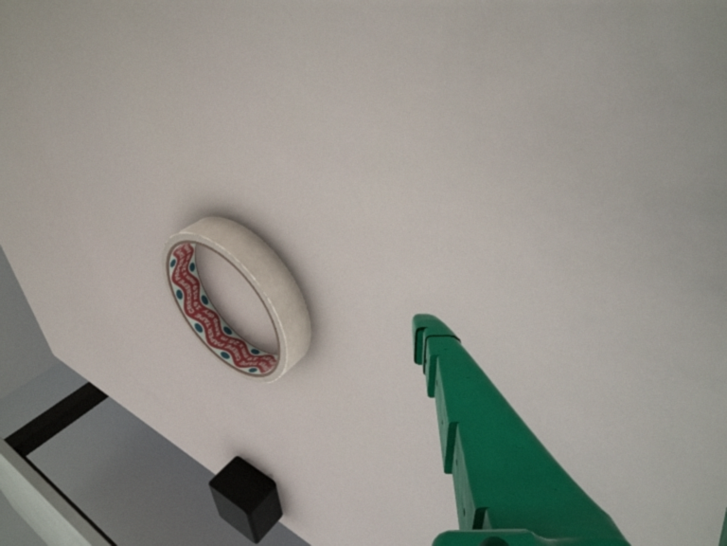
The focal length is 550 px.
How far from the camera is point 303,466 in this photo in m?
0.364

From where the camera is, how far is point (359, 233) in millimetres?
223

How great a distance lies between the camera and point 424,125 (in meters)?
0.180

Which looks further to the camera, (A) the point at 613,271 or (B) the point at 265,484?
(B) the point at 265,484

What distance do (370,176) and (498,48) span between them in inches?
2.65

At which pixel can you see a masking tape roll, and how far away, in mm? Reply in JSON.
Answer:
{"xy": [253, 253], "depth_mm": 258}

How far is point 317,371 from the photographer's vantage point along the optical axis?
0.966ft

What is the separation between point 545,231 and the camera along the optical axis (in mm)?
173

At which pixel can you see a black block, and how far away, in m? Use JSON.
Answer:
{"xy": [251, 496], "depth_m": 0.394}

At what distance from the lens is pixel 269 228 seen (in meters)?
0.258

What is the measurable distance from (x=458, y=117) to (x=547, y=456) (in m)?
0.108

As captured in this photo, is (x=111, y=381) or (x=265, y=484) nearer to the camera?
(x=265, y=484)

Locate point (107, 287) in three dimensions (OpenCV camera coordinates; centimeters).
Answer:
(-19.1, 1.1, 41.3)

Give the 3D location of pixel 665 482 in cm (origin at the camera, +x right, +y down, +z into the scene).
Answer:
(10.6, 7.3, 19.3)

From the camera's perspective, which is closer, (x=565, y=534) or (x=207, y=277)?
(x=565, y=534)

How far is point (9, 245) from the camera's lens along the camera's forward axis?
19.82 inches

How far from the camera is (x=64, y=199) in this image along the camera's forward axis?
14.94 inches

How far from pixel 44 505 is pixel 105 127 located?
1.494 meters

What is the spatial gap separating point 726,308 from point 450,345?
84 millimetres
